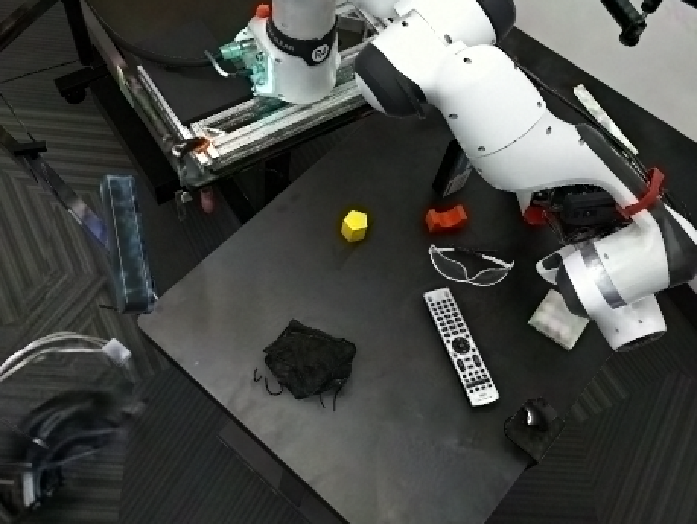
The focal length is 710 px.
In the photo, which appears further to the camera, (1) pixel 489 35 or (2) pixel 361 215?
(2) pixel 361 215

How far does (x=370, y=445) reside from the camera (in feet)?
3.49

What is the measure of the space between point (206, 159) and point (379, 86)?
0.48 metres

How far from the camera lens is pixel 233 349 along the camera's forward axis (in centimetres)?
111.0

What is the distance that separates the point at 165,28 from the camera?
4.878ft

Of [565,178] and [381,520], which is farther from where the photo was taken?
[381,520]

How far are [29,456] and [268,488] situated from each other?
633 millimetres

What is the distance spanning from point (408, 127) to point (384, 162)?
0.10 m

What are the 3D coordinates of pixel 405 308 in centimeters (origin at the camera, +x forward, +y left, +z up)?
(118.7, -9.3, -7.8)

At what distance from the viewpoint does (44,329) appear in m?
1.97

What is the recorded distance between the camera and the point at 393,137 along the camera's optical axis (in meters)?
1.36

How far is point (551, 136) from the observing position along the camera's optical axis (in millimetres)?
880

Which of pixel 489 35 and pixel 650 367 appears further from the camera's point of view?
pixel 650 367

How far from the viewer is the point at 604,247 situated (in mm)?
976

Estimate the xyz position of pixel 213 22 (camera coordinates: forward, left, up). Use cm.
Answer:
(151.0, 28.7, 50.5)

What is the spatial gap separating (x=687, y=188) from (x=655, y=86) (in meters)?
0.72

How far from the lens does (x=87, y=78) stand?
2308 millimetres

